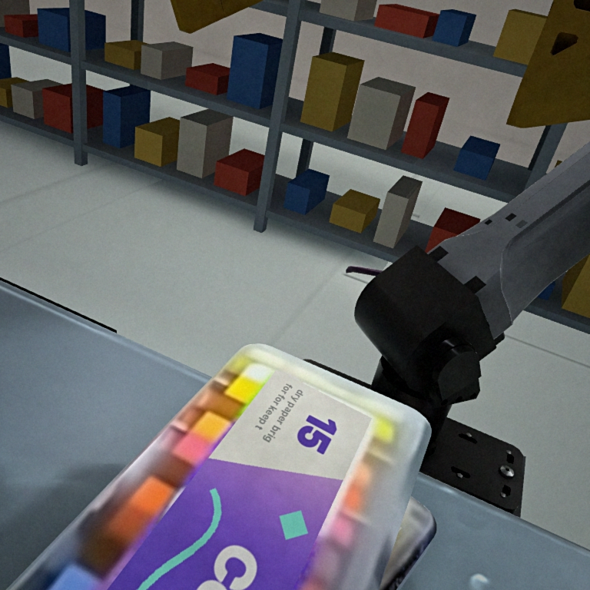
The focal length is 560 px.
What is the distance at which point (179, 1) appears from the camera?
16.1 centimetres

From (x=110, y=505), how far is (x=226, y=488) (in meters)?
0.031

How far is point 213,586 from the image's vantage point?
0.433 ft

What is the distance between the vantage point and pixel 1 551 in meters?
0.193

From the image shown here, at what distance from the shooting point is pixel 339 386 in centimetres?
20.1

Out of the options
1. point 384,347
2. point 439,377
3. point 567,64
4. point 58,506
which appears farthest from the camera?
point 384,347

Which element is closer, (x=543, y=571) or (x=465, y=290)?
(x=543, y=571)

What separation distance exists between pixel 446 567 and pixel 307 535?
100mm

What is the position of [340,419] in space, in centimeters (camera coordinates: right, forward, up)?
(1.5, 18.6, -4.2)

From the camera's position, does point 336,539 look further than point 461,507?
No

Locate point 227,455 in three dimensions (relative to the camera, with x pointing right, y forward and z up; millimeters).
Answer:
(-20, 165, -48)

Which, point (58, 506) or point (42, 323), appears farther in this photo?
point (42, 323)

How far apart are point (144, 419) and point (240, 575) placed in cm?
13.1

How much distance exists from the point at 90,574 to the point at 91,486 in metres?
0.097

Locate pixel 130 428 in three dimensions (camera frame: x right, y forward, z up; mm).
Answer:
(-73, 248, -59)

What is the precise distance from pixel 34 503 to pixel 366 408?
130mm

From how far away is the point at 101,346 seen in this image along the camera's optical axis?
290mm

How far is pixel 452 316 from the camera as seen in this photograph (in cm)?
34.4

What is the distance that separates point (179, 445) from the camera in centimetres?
16.5

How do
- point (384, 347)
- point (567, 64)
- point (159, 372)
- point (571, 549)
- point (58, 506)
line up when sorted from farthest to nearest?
point (384, 347) → point (159, 372) → point (571, 549) → point (58, 506) → point (567, 64)

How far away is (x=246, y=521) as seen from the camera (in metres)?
0.148

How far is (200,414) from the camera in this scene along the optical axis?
17.7cm

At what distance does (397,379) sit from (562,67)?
11.93 inches
